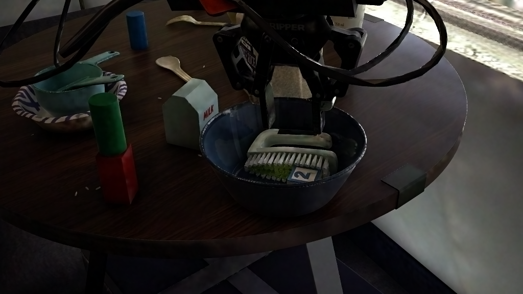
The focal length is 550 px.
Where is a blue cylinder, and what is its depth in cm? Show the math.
Pixel: (138, 23)
Edges: (134, 10), (139, 49)
Size in pixels = √((139 − 134)² + (49 − 10)²) = 39 px
True size ≈ 6.6 cm
Distance from the camera = focal length × true size / size in pixels = 550 × 6.6 / 39 = 93.1 cm
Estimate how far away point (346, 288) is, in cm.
105.0
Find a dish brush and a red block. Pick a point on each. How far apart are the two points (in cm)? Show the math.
Dish brush: at (278, 157), depth ≈ 61.1 cm
Red block: at (110, 171), depth ≈ 57.7 cm
Difference in the image plane ≈ 17.7 cm
Depth difference = 61.1 − 57.7 = 3.4 cm
Distance = √(difference in the image plane² + depth difference²) = √(17.7² + 3.4²) = 18.0 cm
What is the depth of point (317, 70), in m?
0.371
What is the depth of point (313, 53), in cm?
49.1
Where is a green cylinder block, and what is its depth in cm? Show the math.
Pixel: (107, 137)
Edges: (101, 92), (115, 155)
Size in pixels = √((115 − 101)² + (155 − 92)²) = 65 px
True size ≈ 6.5 cm
Distance from the camera = focal length × true size / size in pixels = 550 × 6.5 / 65 = 55.0 cm
